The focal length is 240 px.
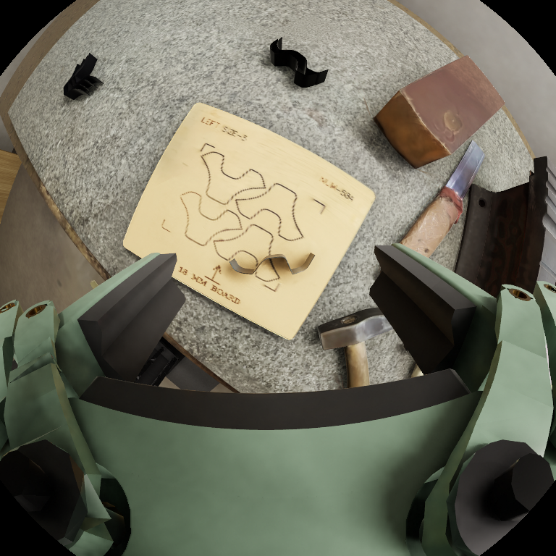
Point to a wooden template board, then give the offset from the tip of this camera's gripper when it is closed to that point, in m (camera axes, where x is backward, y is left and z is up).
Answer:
(250, 183), offset (-0.096, 0.024, 0.077)

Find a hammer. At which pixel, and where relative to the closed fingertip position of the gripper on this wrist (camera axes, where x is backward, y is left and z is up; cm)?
(357, 331), offset (-11.5, -7.9, -5.9)

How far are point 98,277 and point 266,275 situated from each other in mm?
1464

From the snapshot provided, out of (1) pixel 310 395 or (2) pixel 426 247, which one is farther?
(2) pixel 426 247

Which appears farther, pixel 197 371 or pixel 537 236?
pixel 197 371

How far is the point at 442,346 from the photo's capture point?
0.047 m

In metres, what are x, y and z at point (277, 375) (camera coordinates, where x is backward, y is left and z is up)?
(-0.256, 0.000, -0.112)

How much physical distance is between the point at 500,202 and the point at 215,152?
0.338 m

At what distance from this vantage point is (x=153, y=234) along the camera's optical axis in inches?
8.11

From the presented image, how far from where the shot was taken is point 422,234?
209 mm

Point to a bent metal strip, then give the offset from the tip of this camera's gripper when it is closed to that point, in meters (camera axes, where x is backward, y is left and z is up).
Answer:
[310,258], offset (-0.091, -0.028, 0.009)

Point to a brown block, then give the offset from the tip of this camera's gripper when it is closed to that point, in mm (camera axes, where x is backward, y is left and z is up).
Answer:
[420, 124], offset (-44, -123, 124)

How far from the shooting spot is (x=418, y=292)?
5.6 cm

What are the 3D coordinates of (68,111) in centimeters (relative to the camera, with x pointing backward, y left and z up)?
(-18.4, 30.6, 24.2)

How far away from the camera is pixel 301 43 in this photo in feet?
0.591

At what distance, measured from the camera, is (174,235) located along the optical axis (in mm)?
207

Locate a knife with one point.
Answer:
(445,210)

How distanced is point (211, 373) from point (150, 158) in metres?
0.273

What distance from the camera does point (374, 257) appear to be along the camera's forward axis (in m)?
0.231

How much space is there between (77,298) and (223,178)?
1.671 metres

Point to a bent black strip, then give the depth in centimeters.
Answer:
[276,58], 17.3 centimeters

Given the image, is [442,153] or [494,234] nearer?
[442,153]

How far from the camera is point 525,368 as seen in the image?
16 millimetres
